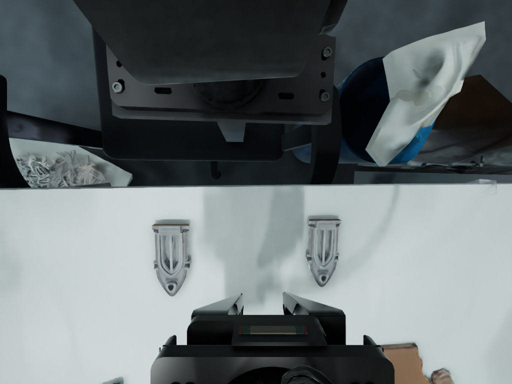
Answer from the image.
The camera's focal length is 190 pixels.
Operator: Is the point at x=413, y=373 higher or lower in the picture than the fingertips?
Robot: lower
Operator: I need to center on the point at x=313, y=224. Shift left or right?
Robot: right
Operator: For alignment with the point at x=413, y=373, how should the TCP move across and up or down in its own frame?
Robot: 19.7 cm right and 13.1 cm down
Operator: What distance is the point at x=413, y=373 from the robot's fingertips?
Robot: 24.6 cm
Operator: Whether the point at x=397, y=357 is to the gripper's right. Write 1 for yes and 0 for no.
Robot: 1
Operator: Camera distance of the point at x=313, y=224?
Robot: 20.5 cm
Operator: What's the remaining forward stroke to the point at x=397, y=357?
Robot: 6.5 cm
